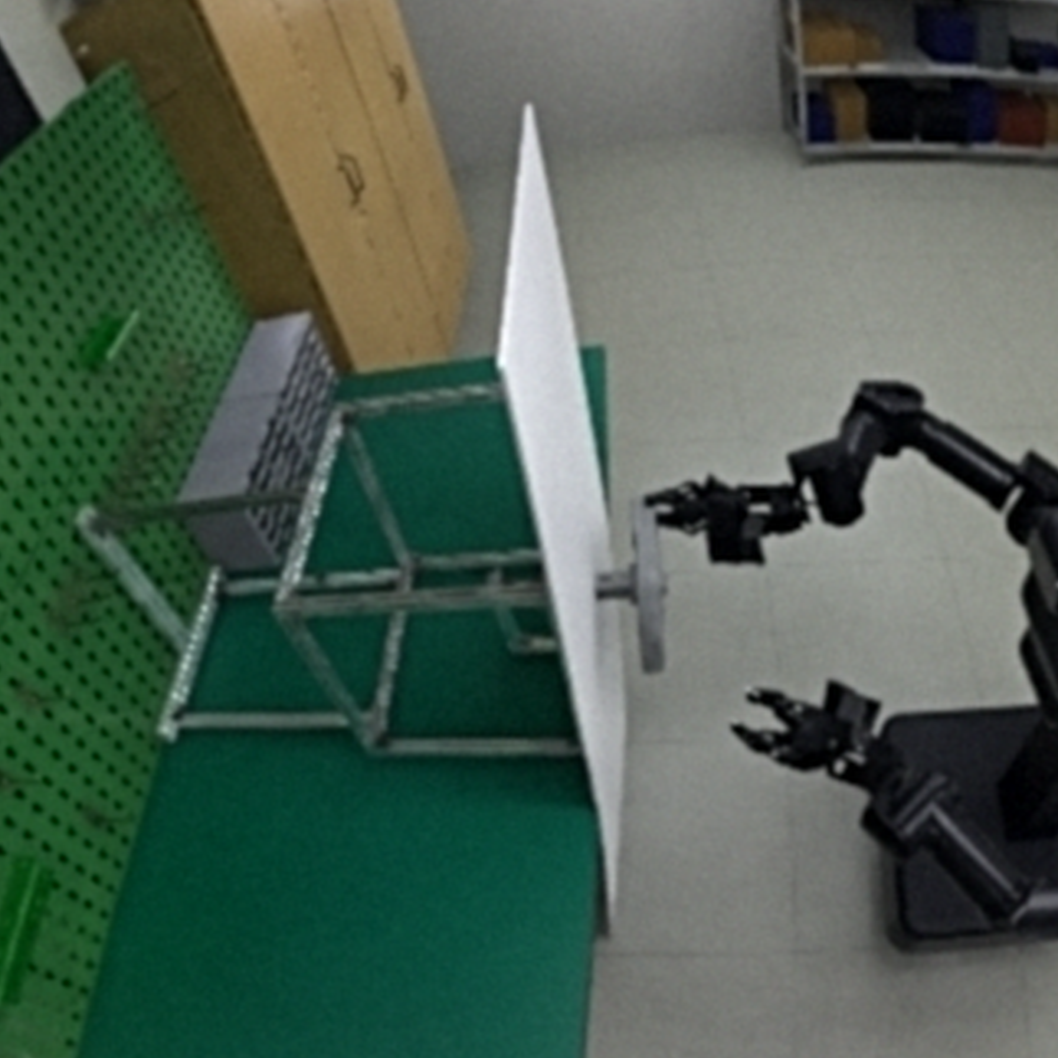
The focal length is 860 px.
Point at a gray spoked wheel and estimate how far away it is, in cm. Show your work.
Position in the image: (650, 650)
Endpoints: (642, 495), (655, 674)
Size in pixels = sqrt((655 - 642)^2 + (674 - 495)^2) = 179 px
Actual size ≈ 28.1 cm
Depth = focal length * actual size / size in pixels = 860 * 28.1 / 179 = 135.0 cm
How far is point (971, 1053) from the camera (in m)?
1.55
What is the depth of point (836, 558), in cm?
246.1
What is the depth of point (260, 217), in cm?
202.6
